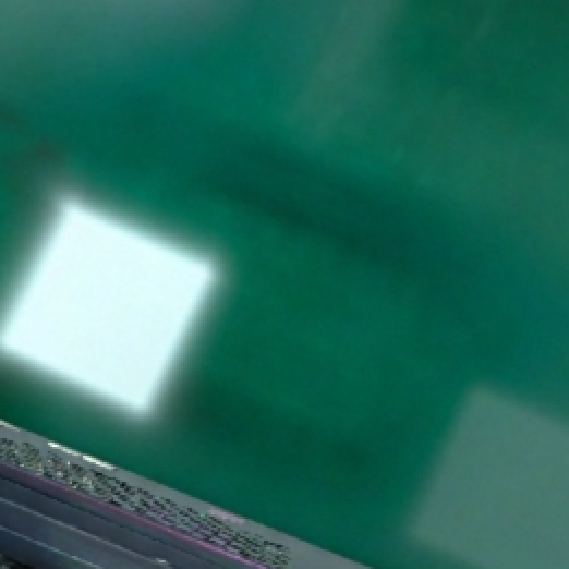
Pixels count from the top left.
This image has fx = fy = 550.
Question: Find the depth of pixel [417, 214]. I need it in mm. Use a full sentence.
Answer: The estimated depth of pixel [417, 214] from the camera is 319 millimeters.

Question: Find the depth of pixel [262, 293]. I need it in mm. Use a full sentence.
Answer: The estimated depth of pixel [262, 293] from the camera is 301 millimeters.

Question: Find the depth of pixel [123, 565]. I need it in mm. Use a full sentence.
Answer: The estimated depth of pixel [123, 565] from the camera is 95 millimeters.

